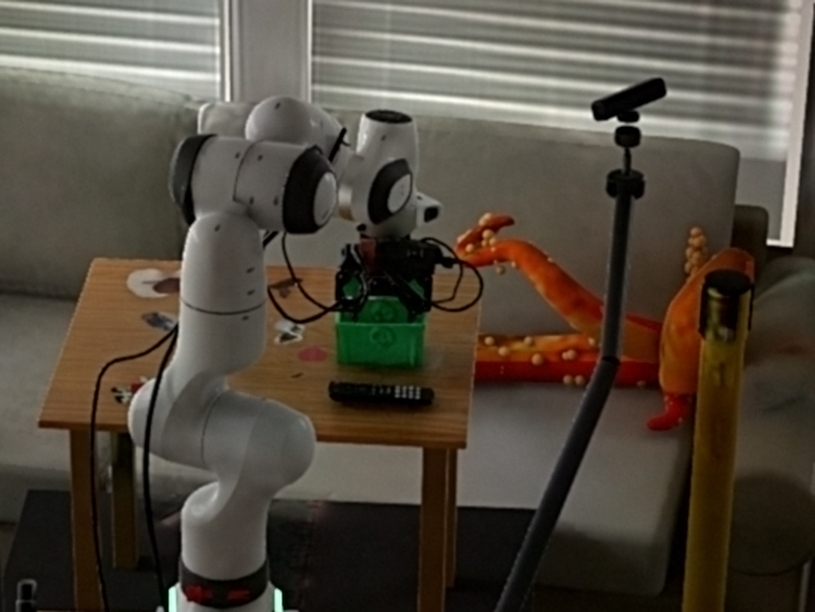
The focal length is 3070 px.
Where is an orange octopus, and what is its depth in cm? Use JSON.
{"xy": [529, 361], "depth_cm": 551.6}
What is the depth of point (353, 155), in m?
4.273
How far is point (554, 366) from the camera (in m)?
5.512
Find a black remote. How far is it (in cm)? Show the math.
Position in the image: (350, 393)
Edge pixels: (326, 390), (434, 398)
Apparent span = √((434 - 326)² + (398 - 390)²) = 108 px
True span ≈ 15.3 cm
Distance = focal length × true span / apparent span = 3070 × 15.3 / 108 = 434.9 cm
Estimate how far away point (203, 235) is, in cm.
384.2
